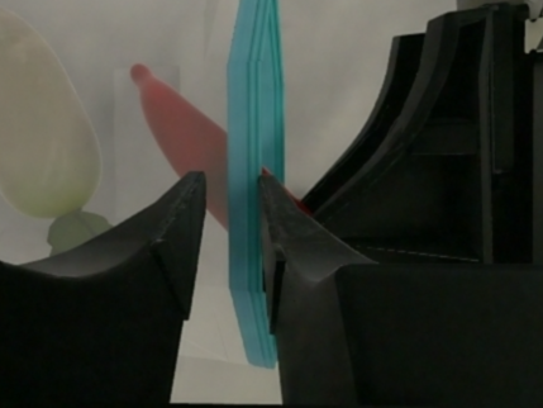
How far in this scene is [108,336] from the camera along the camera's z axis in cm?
6.4

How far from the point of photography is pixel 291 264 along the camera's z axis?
7.4 centimetres

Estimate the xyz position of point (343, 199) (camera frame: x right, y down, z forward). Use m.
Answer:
(0.025, -0.002, 0.147)

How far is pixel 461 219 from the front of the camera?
0.480 ft

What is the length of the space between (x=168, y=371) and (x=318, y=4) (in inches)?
12.07

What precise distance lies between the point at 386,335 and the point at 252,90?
0.120 m

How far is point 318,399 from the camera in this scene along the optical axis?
0.173 feet

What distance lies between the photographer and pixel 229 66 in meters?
0.142

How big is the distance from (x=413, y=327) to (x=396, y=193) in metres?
0.121

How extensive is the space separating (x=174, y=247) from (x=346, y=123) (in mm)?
301

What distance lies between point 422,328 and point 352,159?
0.155 metres

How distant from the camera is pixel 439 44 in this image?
119mm

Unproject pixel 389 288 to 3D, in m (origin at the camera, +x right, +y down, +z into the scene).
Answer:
(0.010, 0.007, 0.036)

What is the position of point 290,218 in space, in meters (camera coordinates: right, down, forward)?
(0.004, 0.003, 0.103)

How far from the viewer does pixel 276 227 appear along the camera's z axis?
0.098m

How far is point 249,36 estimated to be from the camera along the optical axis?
0.483 ft

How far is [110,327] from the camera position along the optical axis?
2.54 inches
